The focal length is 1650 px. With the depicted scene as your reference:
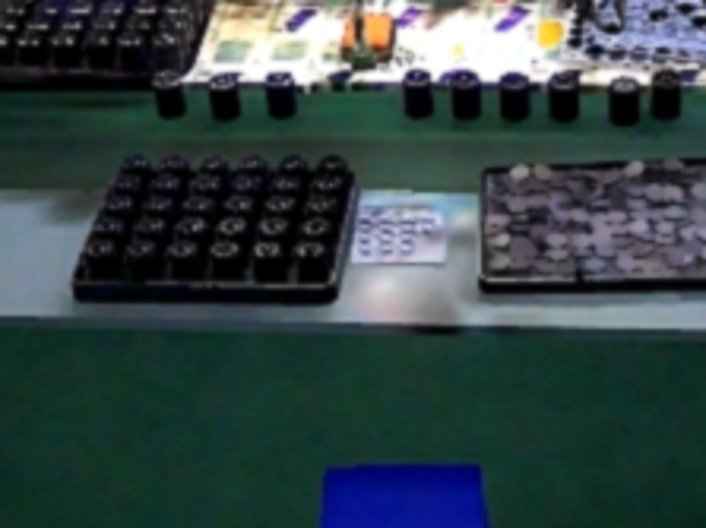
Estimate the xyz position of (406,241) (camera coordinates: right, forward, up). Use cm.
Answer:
(9.9, 302.8, 4.1)

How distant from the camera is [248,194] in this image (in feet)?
10.05

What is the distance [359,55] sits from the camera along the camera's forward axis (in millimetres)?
3496

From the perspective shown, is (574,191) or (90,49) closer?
(574,191)

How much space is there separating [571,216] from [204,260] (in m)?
0.67

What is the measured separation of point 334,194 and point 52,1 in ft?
3.49

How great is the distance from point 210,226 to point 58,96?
2.411ft

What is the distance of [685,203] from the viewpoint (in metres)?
3.01

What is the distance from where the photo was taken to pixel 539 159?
3.25m

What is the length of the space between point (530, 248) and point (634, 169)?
0.968ft

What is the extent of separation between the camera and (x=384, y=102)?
3.46 m

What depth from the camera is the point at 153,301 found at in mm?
2961

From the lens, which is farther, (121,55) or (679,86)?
(121,55)

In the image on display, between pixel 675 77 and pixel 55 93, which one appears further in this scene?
pixel 55 93

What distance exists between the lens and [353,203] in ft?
10.14

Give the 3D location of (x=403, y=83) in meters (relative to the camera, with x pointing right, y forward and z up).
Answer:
(0.104, 3.365, 0.369)

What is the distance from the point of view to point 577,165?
313.9cm
